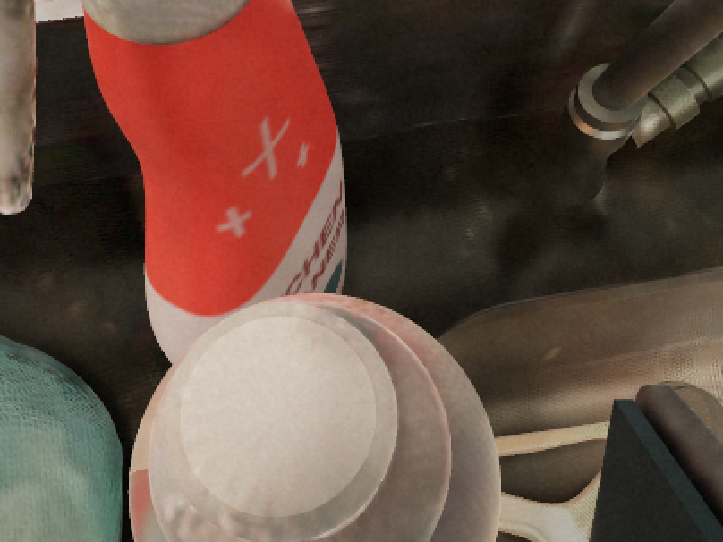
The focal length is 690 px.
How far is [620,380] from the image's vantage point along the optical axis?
1.560 feet

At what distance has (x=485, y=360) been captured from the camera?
16.53 inches

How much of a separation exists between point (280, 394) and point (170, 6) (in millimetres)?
71

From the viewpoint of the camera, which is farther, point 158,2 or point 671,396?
point 158,2

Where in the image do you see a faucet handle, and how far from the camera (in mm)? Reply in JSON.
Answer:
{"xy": [714, 58], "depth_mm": 288}

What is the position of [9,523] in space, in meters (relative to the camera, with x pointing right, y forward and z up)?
(-0.118, 0.231, -0.084)

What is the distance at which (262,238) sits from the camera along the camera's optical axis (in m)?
0.184

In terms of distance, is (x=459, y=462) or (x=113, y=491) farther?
(x=113, y=491)

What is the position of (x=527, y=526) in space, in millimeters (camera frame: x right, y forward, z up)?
(99, 430, -153)

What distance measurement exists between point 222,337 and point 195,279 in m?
0.126

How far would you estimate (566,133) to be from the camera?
0.996 ft

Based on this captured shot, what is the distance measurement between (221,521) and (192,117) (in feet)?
0.284

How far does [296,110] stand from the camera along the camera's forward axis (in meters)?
0.163

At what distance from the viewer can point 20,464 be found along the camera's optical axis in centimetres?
23.8

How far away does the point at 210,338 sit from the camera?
0.064 meters

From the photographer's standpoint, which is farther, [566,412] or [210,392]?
[566,412]

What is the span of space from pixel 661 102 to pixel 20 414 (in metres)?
0.283

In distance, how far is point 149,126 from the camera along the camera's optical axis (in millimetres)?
129
